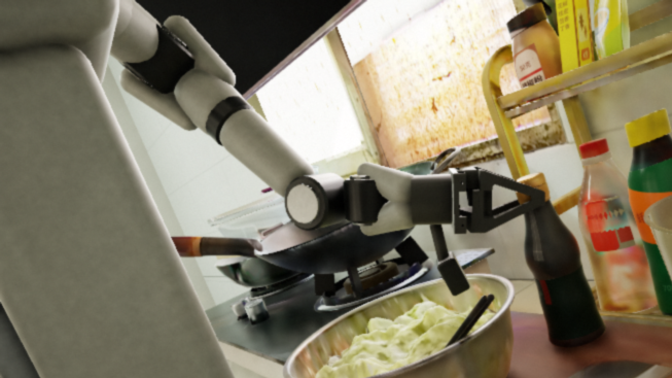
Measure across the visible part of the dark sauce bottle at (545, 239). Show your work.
Actual size ≈ 20.2 cm
Endpoints: (524, 176), (581, 346)
Size in pixels = √((581 − 524)² + (346 − 176)²) = 179 px
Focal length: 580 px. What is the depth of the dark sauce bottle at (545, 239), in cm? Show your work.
Depth = focal length × actual size / size in pixels = 580 × 20.2 / 179 = 65.5 cm
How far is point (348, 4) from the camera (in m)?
1.00
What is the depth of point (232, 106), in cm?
70.7
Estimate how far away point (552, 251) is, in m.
0.63
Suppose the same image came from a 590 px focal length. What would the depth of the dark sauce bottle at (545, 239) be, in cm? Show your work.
Depth = focal length × actual size / size in pixels = 590 × 20.2 / 179 = 66.6 cm
